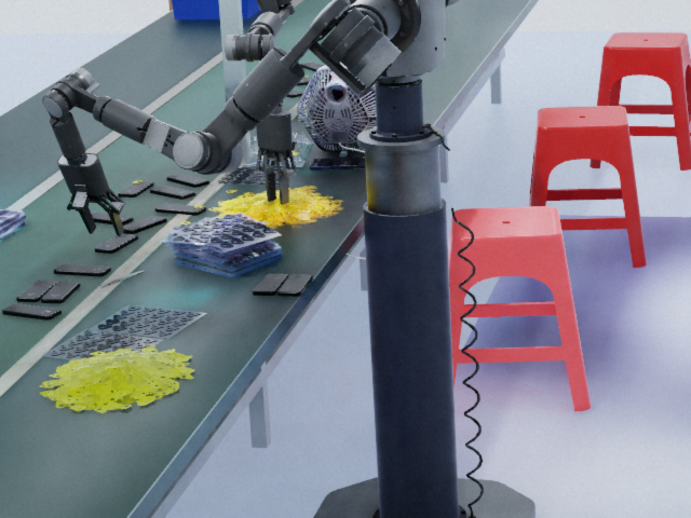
Question: Find the depth of the dark rectangular slab seen at column 270, row 280. I need it in meters.
Answer: 3.95 meters

Question: Would you say the point at column 207, row 414 is behind the red plastic stool seen at column 503, row 255, depth-wise, from the camera's view?
Answer: no

Question: The point at column 342, row 125 — depth? I need it in meters.
Answer: 4.83 meters

Question: Checking: how far is the point at column 147, row 195 from my camera right now? I need it in meters.
Answer: 4.63 meters

